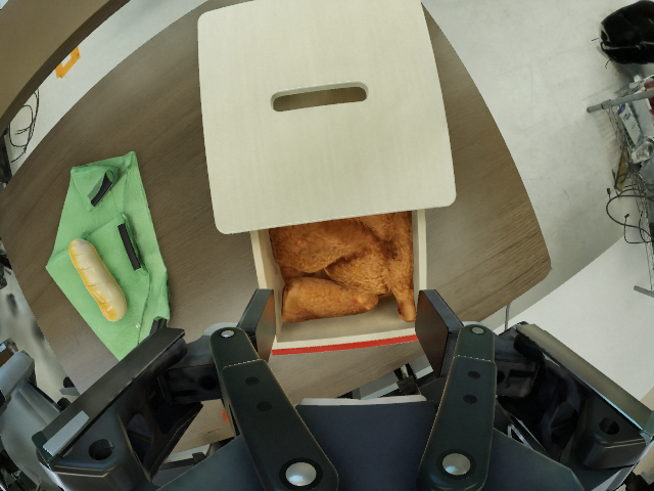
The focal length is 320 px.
[request] How far forward, along the gripper's axis, is the spot at (292, 104) from the tips of the jaws? A rough figure will do.
[reply] 0.16 metres.
[request] Tell me the distance between the camera and the yellow toy bread at (112, 303). A rough figure will do.
[reply] 0.28 metres.
[request] how far are the fingertips from the wooden drawer box at (321, 124)? A rough figure will do.
[reply] 0.10 metres.
[request] Determine whether the spot at (492, 297) or the spot at (184, 31) is closer to the gripper's fingertip.
[reply] The spot at (492, 297).
[request] Move the jaws to point at the yellow toy bread at (112, 303): how far each way? A rough figure will do.
[reply] Left by 0.23 metres, down by 0.07 metres.
[request] Could you tell me how far to the left or right the spot at (292, 104) is from the fingers? A rough figure will do.
[reply] Left by 0.04 metres.
[request] In the wrist cam view, is the spot at (292, 104) up or down from where the gripper points, and by how much? A rough figure will do.
[reply] Up by 0.12 metres.
